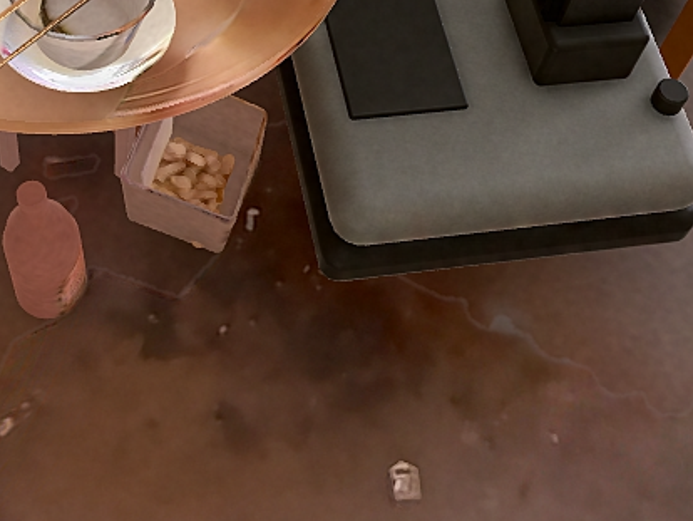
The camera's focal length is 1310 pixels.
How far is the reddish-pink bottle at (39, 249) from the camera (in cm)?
150.0
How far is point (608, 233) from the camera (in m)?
1.63
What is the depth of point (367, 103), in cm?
158.5
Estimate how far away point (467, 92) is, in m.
1.61
